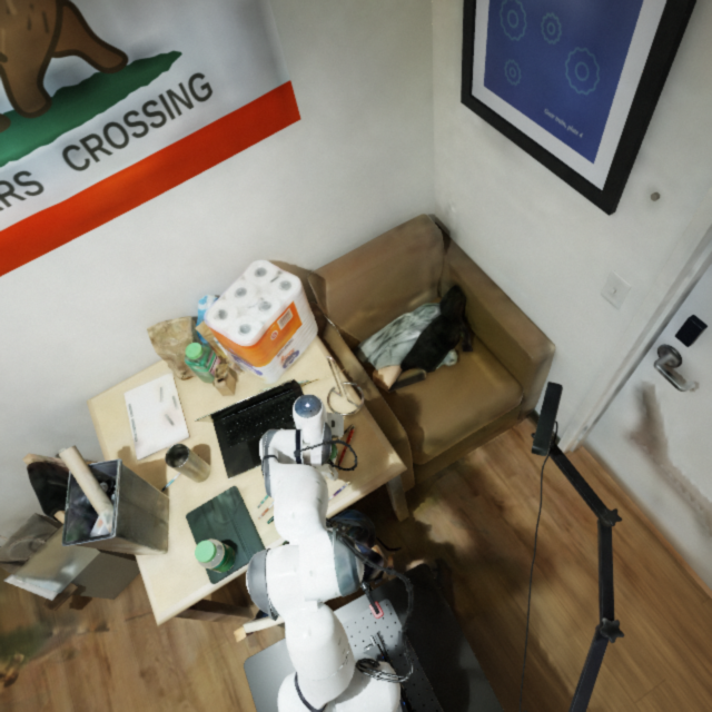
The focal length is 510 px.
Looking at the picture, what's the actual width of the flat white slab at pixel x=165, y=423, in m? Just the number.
0.20
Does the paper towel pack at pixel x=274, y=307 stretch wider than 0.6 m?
no
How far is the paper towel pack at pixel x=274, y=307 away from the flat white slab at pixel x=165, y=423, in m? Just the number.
0.62
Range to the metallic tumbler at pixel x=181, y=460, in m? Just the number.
1.70
